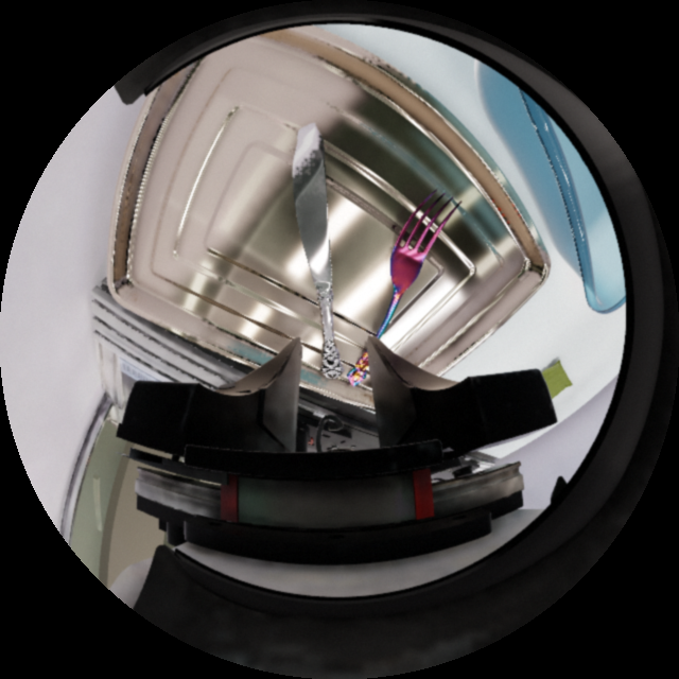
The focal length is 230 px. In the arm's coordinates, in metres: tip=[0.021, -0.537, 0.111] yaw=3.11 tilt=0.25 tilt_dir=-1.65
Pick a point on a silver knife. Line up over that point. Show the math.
Silver knife: pixel (311, 160)
Spot straight below the gripper: (332, 296)
Error right in the image ≈ -0.010 m
Error up in the image ≈ 0.102 m
Image right, in the arm's axes = (cos(yaw), sin(yaw)) = (cos(3.11), sin(3.11)) = (-1.000, 0.032)
Image up, in the arm's axes = (-sin(yaw), cos(yaw)) = (-0.032, -1.000)
Move = error right × image right + error up × image up = -0.010 × (-1.000, 0.032) + 0.102 × (-0.032, -1.000) = (0.007, -0.102) m
New position = tip + move = (0.021, -0.537) + (0.007, -0.102) = (0.028, -0.639) m
Length of the move = √(0.007² + (-0.102)²) = 0.102 m
Lined up already (within 0.02 m)? 0.102 ≥ 0.02, so no
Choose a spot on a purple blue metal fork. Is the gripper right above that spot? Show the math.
Purple blue metal fork: pixel (408, 265)
Spot straight below the gripper: (332, 296)
Error right in the image ≈ 0.058 m
Error up in the image ≈ 0.027 m
Image right, in the arm's axes = (cos(yaw), sin(yaw)) = (cos(3.11), sin(3.11)) = (-1.000, 0.032)
Image up, in the arm's axes = (-sin(yaw), cos(yaw)) = (-0.032, -1.000)
Move = error right × image right + error up × image up = 0.058 × (-1.000, 0.032) + 0.027 × (-0.032, -1.000) = (-0.059, -0.025) m
New position = tip + move = (0.021, -0.537) + (-0.059, -0.025) = (-0.038, -0.562) m
Length of the move = √((-0.059)² + (-0.025)²) = 0.064 m
Lined up (within 0.02 m)? 0.064 ≥ 0.02, so no
